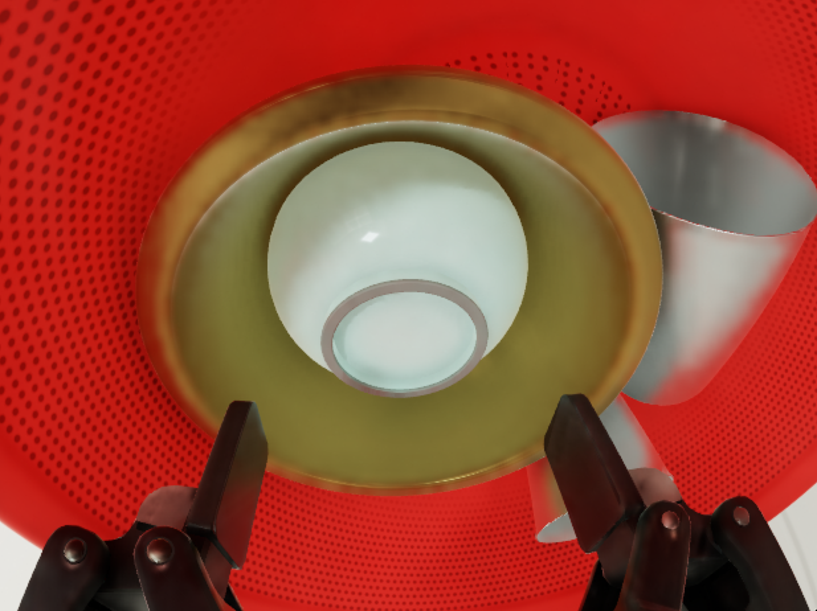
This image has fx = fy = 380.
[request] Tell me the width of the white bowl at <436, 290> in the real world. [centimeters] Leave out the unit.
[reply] 10.6
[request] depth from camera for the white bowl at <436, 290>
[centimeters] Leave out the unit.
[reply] 12.4
